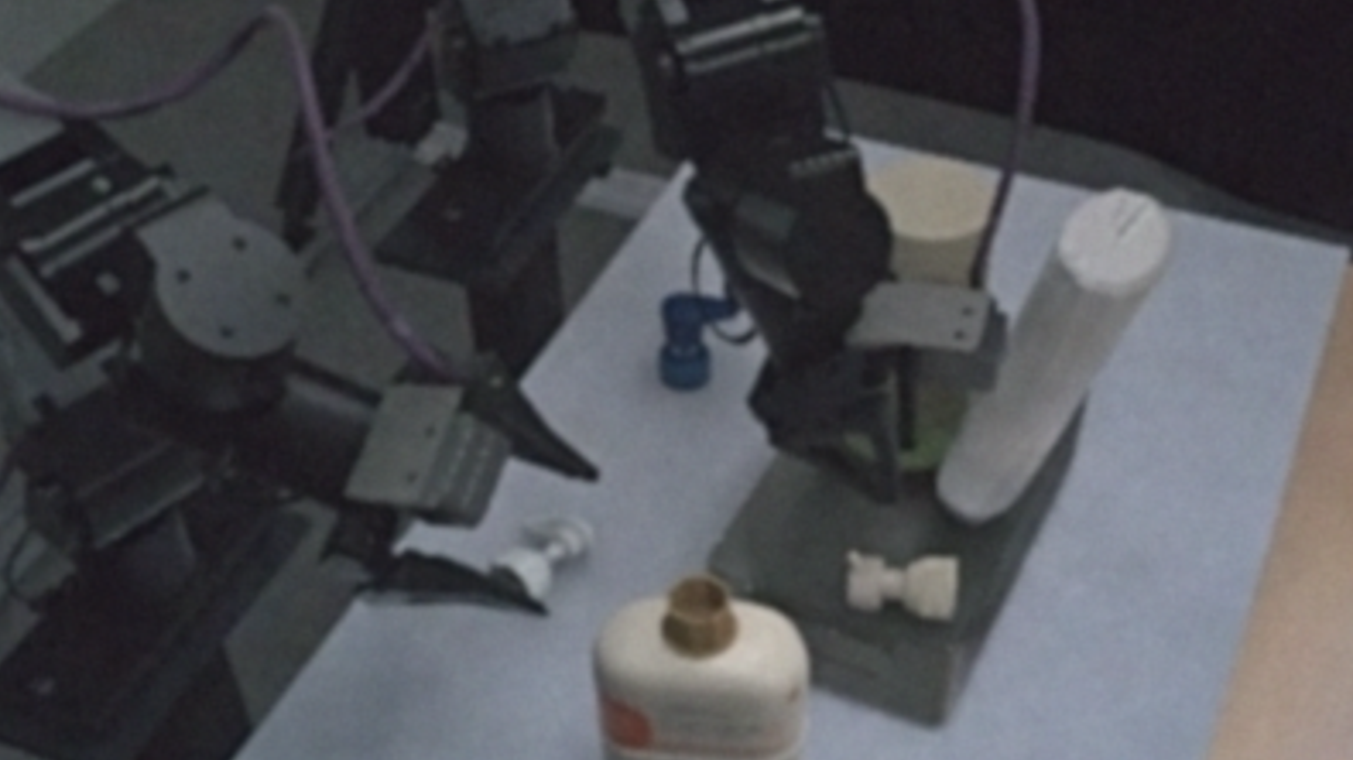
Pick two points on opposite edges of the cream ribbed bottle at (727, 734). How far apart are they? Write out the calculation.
Actual size ≈ 9.7 cm
Opposite edges: (599, 734), (804, 734)
Apparent size = 804 - 599 = 205 px
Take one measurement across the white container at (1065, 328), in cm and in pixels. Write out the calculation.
Actual size ≈ 20.9 cm
Opposite edges: (953, 516), (1145, 195)
Apparent size = √((1145 - 953)² + (516 - 195)²) = 374 px
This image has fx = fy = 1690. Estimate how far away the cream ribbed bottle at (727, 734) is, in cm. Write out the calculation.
Depth = focal length × actual size / apparent size = 1690 × 9.7 / 205 = 80.0 cm
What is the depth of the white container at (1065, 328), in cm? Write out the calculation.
Depth = focal length × actual size / apparent size = 1690 × 20.9 / 374 = 94.4 cm
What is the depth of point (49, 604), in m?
0.957
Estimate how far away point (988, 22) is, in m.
2.321
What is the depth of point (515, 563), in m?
0.989
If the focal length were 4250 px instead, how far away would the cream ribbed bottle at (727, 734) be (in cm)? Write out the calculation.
Depth = focal length × actual size / apparent size = 4250 × 9.7 / 205 = 201.1 cm
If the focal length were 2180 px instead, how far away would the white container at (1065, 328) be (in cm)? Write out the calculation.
Depth = focal length × actual size / apparent size = 2180 × 20.9 / 374 = 121.8 cm
